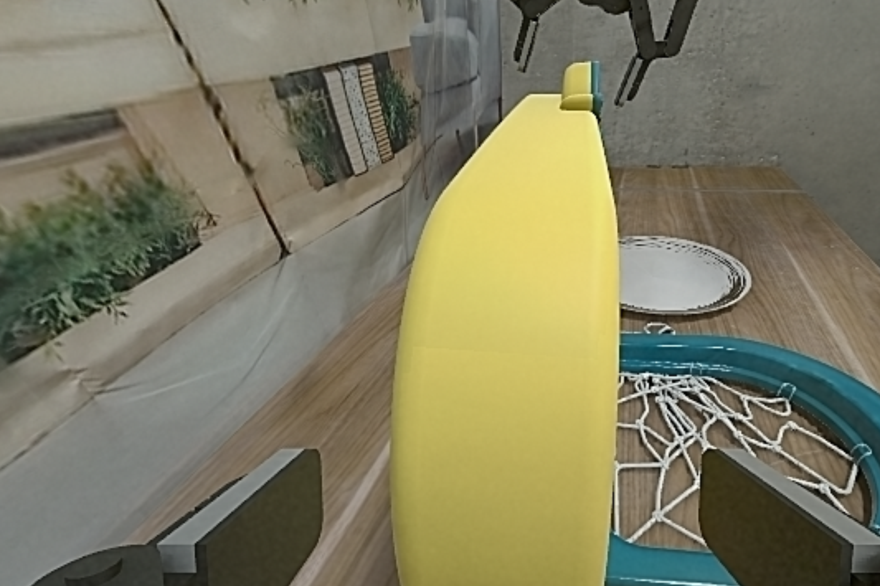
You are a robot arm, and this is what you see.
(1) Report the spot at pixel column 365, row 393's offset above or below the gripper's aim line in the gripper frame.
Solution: 0.074 meters down
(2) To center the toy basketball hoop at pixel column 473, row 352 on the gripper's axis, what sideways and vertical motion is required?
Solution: 0.009 meters left / 0.029 meters up
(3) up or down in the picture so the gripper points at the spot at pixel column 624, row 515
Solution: down
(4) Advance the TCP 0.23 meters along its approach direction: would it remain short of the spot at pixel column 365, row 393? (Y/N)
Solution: Y
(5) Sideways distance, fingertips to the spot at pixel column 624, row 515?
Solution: 0.100 meters right
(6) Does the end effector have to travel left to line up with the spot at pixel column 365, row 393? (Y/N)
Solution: Y
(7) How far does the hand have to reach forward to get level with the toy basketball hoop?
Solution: 0.007 meters
